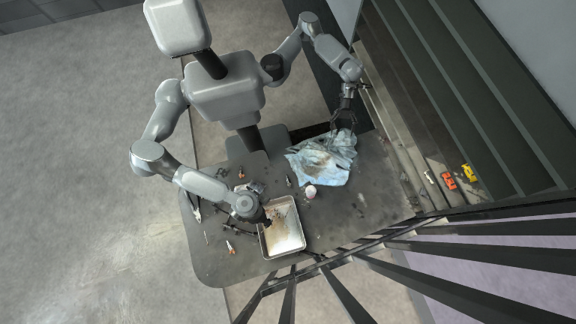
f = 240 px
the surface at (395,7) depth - 0.962m
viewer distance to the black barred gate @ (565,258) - 0.306m
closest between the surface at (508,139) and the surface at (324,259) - the surface at (508,139)
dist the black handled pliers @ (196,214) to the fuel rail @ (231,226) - 0.198m
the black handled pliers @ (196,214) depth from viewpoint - 1.217m
